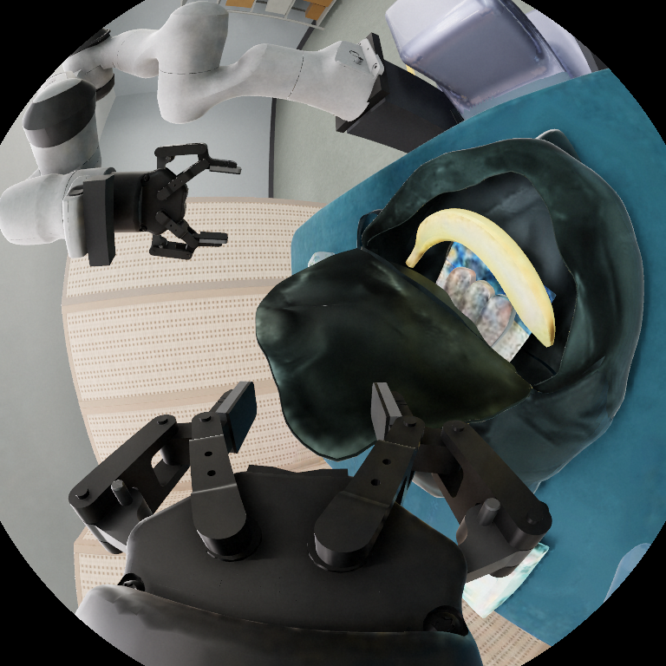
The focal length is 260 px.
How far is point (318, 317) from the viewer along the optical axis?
0.227 m

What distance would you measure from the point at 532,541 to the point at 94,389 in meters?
1.376

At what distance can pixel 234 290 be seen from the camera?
1074 millimetres

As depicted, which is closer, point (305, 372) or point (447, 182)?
point (305, 372)

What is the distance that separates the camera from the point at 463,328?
0.670 ft

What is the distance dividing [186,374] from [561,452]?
1.215 metres

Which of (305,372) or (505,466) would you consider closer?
(505,466)

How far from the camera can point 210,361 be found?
106.9cm

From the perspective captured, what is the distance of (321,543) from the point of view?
3.9 cm

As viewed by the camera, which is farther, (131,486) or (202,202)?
(202,202)

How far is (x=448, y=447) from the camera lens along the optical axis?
82 millimetres

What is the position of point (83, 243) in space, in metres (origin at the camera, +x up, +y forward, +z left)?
(0.087, 0.163, 0.242)

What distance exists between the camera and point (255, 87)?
296 millimetres

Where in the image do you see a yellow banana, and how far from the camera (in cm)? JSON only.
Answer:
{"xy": [540, 316], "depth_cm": 16.1}

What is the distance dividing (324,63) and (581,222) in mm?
466

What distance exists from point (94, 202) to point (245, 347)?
1020 millimetres

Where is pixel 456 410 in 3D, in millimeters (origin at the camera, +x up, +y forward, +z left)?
(-47, 143, -75)

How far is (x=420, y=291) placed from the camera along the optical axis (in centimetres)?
25.0
